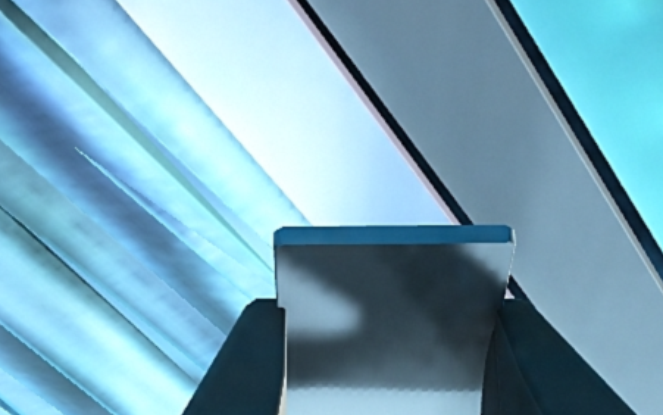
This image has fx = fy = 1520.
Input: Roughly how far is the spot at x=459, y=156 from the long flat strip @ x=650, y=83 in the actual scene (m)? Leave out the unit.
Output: 0.025
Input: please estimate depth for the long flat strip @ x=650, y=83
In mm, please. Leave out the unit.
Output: 159
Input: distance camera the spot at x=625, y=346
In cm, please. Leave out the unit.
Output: 20.7
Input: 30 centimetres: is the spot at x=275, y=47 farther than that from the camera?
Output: No.
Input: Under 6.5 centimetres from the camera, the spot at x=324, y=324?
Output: No.
